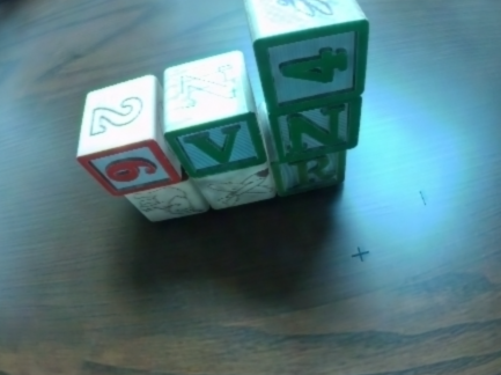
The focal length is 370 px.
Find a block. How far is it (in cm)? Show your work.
Pixel: (220, 133)
Edge pixels: (195, 60), (221, 171)
Span in the image = √((221 − 195)² + (171 − 60)²) = 114 px
Actual span ≈ 4.1 cm
Distance from the camera = focal length × actual span / span in the image = 370 × 4.1 / 114 = 13.3 cm
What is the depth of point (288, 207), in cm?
16.0
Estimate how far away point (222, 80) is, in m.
0.123
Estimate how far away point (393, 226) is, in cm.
14.8
